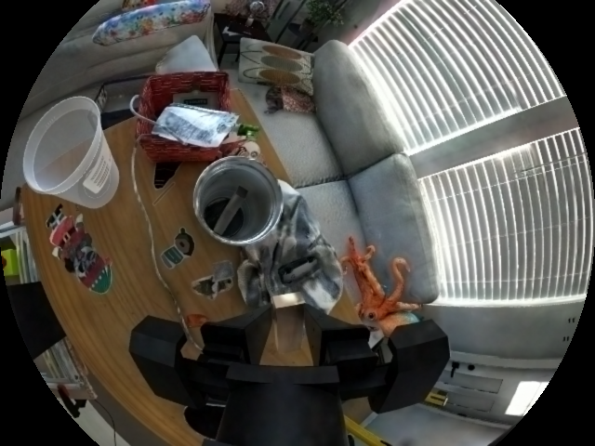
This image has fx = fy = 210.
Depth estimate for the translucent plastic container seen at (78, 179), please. About 118 millimeters
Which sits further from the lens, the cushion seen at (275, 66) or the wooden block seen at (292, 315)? The cushion
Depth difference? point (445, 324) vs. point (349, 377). About 975 millimeters
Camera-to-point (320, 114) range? About 1160 millimeters
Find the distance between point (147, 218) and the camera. About 196 millimeters
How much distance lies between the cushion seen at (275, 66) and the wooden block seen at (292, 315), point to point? About 1201 millimeters
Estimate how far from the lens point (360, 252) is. About 1157 millimeters
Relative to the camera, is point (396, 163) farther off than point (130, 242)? Yes
